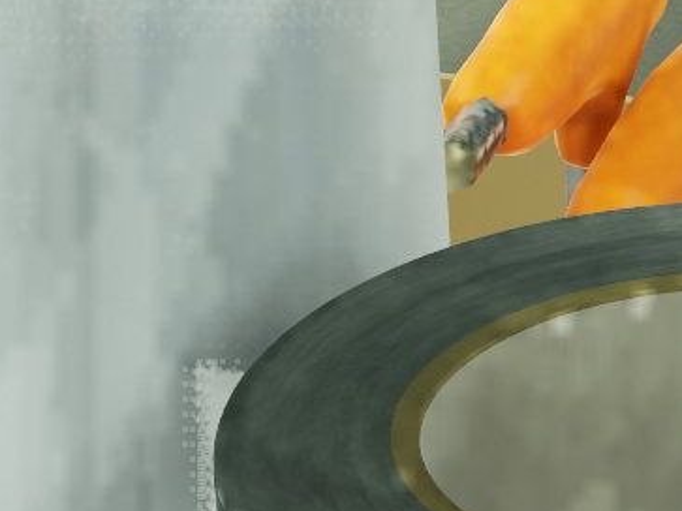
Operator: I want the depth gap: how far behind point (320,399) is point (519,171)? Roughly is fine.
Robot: around 56 in
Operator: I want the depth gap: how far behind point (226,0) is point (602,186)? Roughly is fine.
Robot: around 14 in
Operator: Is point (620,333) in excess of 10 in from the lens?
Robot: yep
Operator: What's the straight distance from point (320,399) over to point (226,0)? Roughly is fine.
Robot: around 2 in
